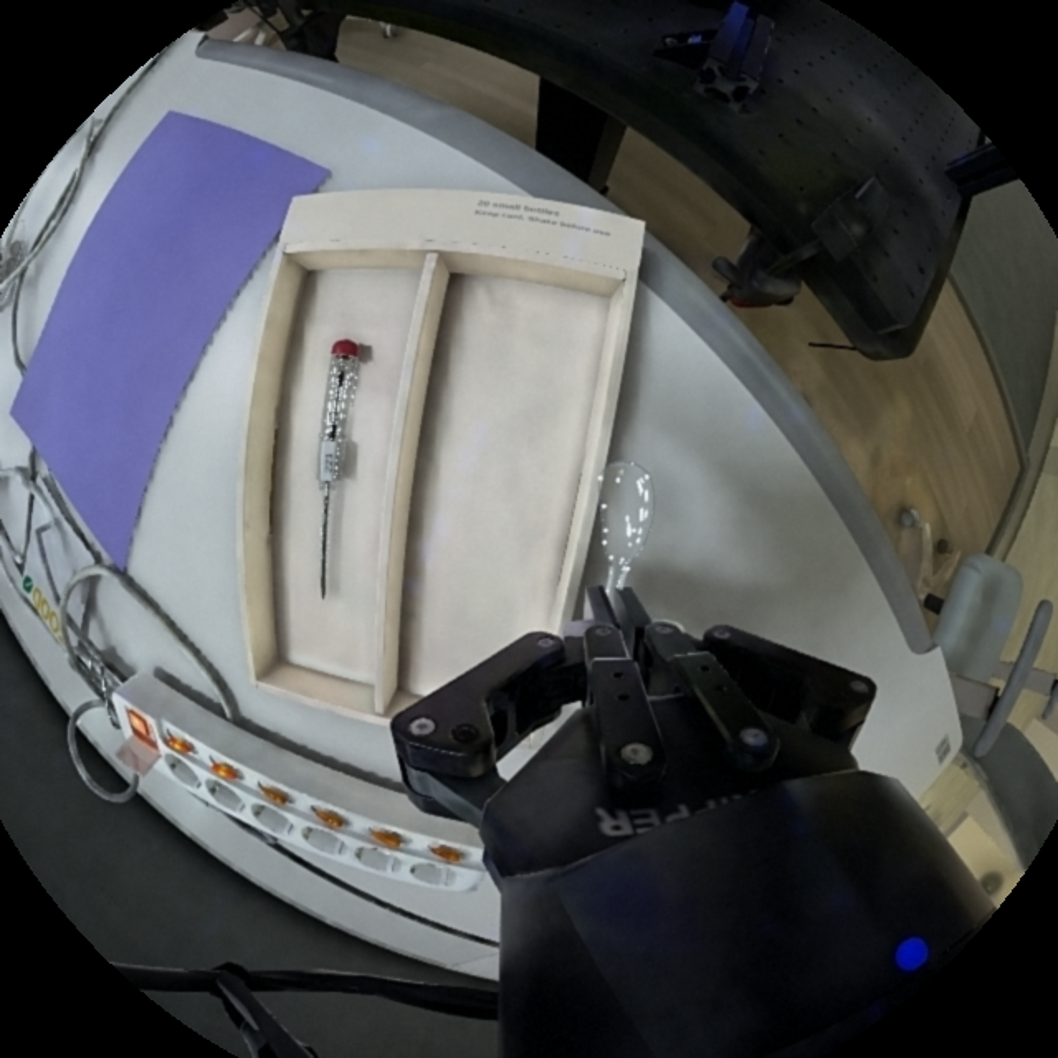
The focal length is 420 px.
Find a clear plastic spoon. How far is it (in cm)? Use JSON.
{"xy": [635, 524], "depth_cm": 15.9}
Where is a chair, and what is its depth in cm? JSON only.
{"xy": [986, 589], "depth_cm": 55.5}
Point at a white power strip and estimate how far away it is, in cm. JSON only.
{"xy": [308, 797], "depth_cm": 21.2}
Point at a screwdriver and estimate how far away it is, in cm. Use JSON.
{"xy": [336, 407], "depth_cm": 18.5}
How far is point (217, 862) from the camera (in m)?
0.30
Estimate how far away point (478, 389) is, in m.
0.20
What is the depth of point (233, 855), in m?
0.30
